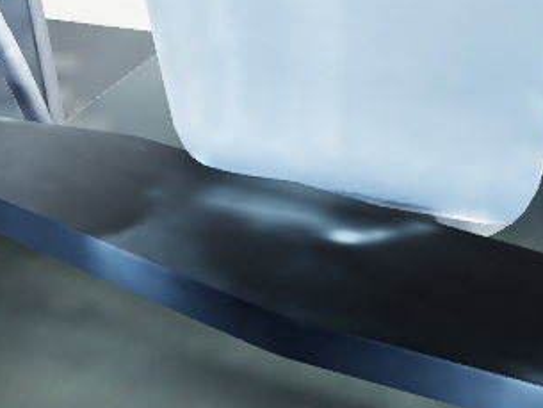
what depth is pixel (120, 348) at
(in centimeters) Tell me briefly.
The camera depth at pixel (120, 348) is 10.8 centimetres.
Which sits in front relative to the camera, pixel (121, 189) or pixel (317, 350)? Answer in a sentence.
Comparing pixel (121, 189) with pixel (317, 350), the nearer to the camera is pixel (317, 350).
Work out how far pixel (470, 163) is from the camera's viewpoint. (in centimeters) Tell me briefly.
The range from the camera to pixel (470, 163) is 11.6 centimetres.
If I'm looking through this camera, how far away is pixel (478, 161)? (in centimeters) Answer in a sentence.
From the look of it, pixel (478, 161) is 11.5 centimetres from the camera.
Give me the direct distance from pixel (120, 348) to pixel (465, 189). (in centimeters) Answer in a sentence.
The direct distance between pixel (120, 348) and pixel (465, 189) works out to 5.6 centimetres.
Depth estimate for pixel (314, 100), please. (in centimeters) Answer in a sentence.
From the look of it, pixel (314, 100) is 11.9 centimetres from the camera.
